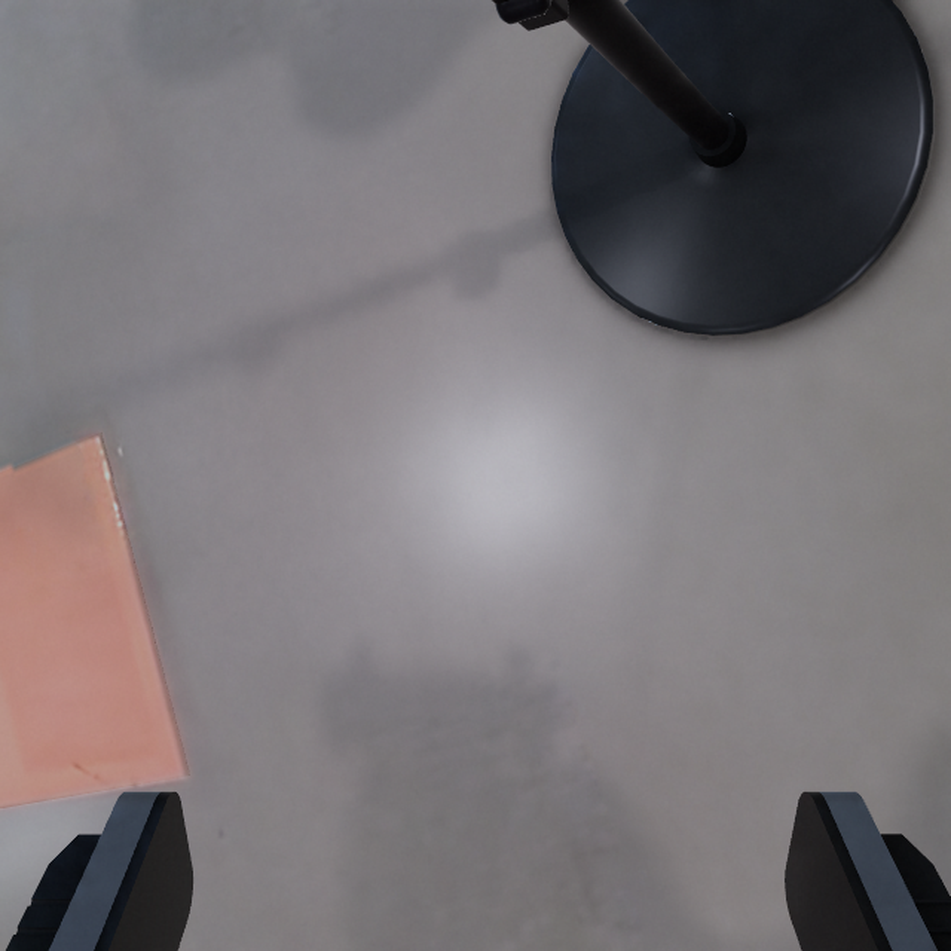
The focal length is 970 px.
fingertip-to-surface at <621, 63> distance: 0.357 m
